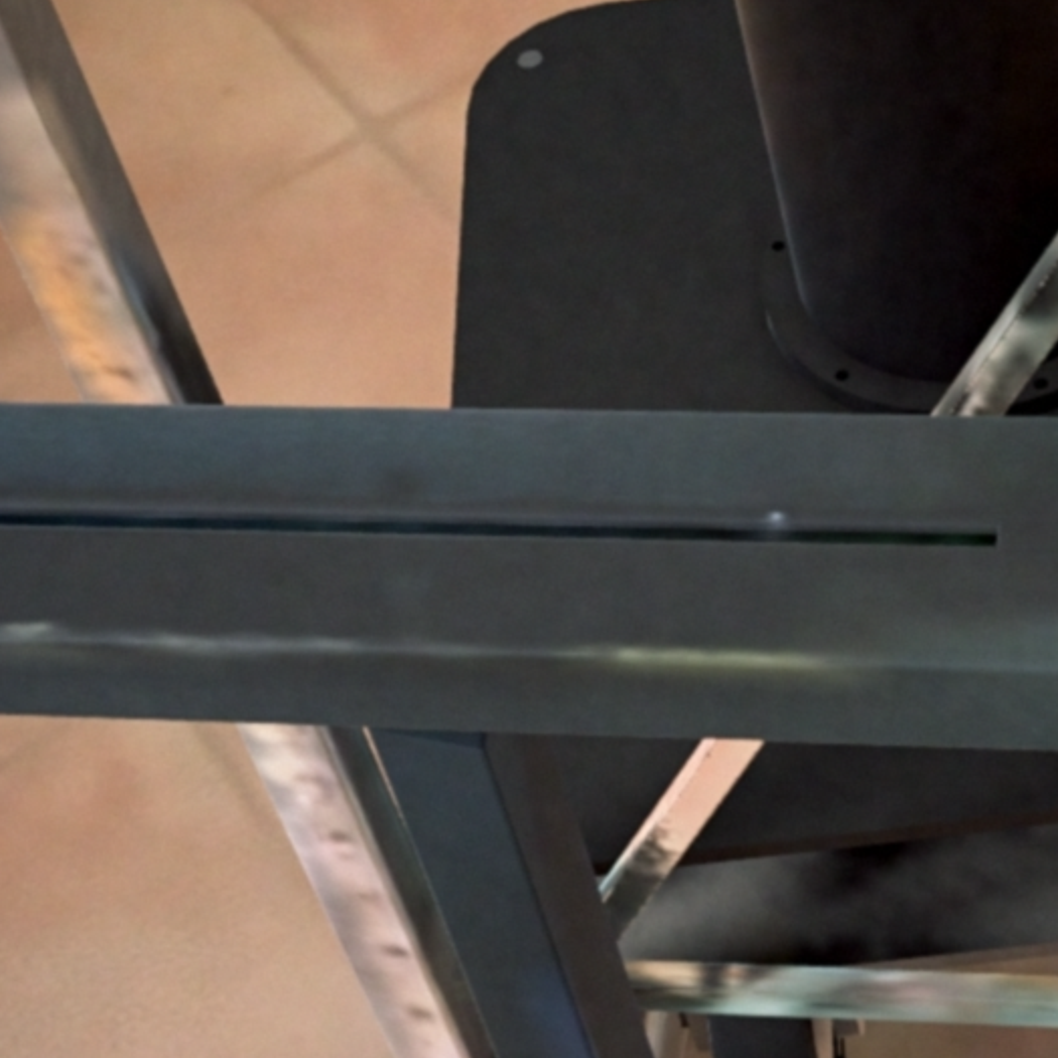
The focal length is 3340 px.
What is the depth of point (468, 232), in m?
1.601
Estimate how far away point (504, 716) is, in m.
0.685
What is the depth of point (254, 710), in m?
0.696
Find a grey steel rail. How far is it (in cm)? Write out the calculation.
Position in the image: (327, 510)
Opposite edges: (606, 735), (613, 411)
Apparent span = √((613 − 606)² + (735 − 411)²) = 324 px
Actual span ≈ 6.8 cm
Depth = focal length × actual span ÷ apparent span = 3340 × 6.8 ÷ 324 = 70.1 cm
